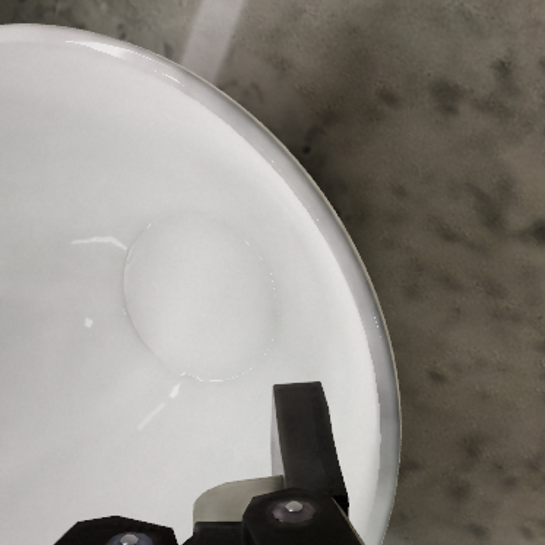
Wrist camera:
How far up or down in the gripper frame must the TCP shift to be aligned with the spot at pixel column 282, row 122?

3.6 cm up

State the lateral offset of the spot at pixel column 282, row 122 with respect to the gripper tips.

1.9 cm to the left

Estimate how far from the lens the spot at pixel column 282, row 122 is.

23.2 cm

